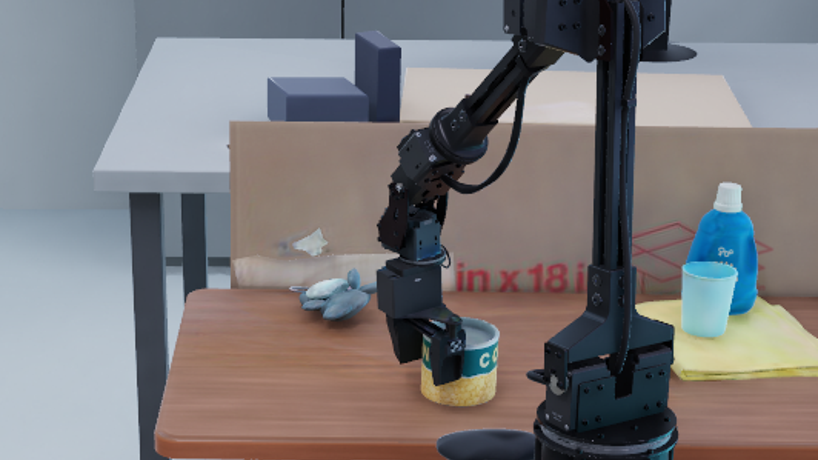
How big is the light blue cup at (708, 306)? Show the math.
Actual size ~ 7.4 cm
Opposite edges: (707, 336), (710, 261)
Size in pixels = sqrt((710 - 707)**2 + (336 - 261)**2) = 75 px
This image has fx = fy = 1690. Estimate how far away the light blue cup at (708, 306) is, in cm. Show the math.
Depth = focal length * actual size / size in pixels = 1690 * 7.4 / 75 = 166.7 cm
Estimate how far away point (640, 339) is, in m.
1.200
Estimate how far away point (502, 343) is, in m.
1.582
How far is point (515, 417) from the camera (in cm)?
143.3
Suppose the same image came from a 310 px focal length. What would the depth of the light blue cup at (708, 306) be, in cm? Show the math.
Depth = focal length * actual size / size in pixels = 310 * 7.4 / 75 = 30.6 cm
